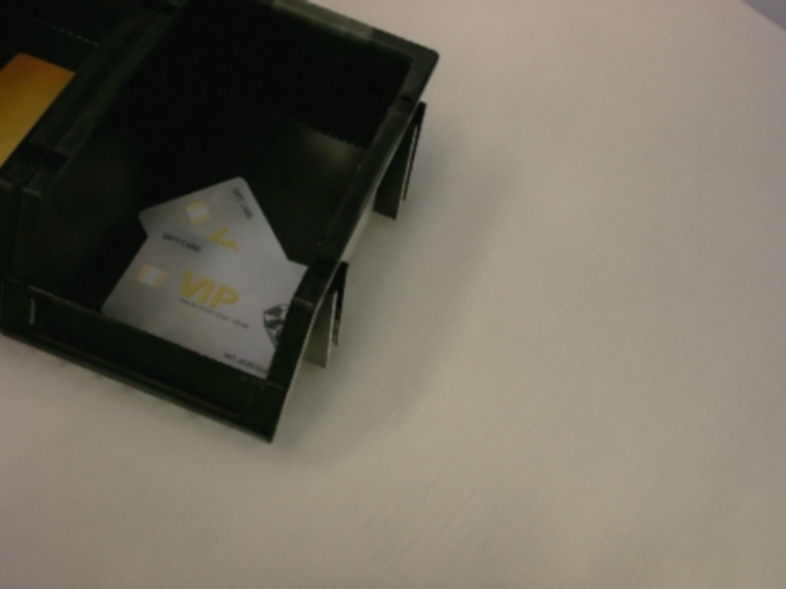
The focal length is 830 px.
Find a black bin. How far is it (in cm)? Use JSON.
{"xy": [287, 80], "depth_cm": 41.6}
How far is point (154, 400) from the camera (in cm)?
36.4
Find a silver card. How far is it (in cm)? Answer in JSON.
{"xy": [215, 205], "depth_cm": 40.7}
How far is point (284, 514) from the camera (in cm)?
35.1
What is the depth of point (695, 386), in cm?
40.9
